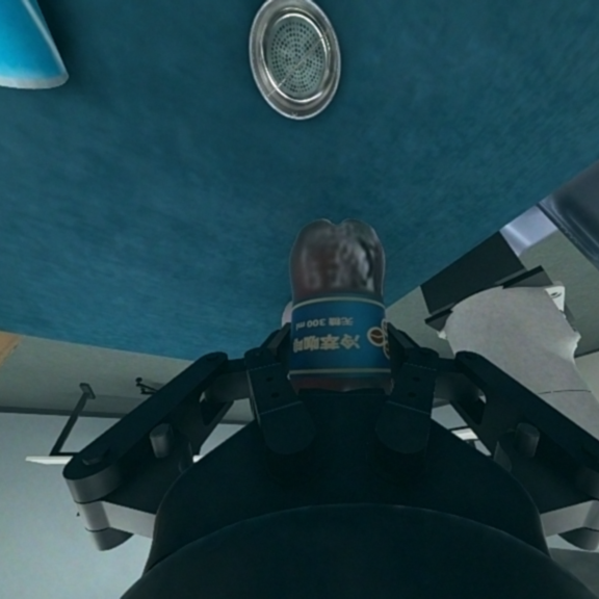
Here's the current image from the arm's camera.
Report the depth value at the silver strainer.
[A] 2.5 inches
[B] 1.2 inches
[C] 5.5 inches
C

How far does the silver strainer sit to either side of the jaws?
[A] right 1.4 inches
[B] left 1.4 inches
B

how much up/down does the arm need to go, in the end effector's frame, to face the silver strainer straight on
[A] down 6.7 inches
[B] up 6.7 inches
B

